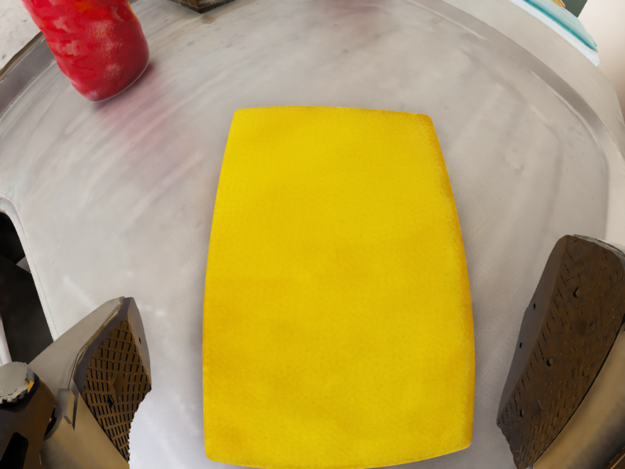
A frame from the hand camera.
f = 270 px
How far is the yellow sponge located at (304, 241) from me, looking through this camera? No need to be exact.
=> 7 centimetres
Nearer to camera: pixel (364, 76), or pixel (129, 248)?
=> pixel (129, 248)
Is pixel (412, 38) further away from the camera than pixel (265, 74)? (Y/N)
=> Y
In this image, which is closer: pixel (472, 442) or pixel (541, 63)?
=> pixel (472, 442)
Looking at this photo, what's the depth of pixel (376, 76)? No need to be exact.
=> 13 centimetres
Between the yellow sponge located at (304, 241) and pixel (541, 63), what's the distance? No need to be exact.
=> 27 centimetres
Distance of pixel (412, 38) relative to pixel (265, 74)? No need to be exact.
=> 11 centimetres
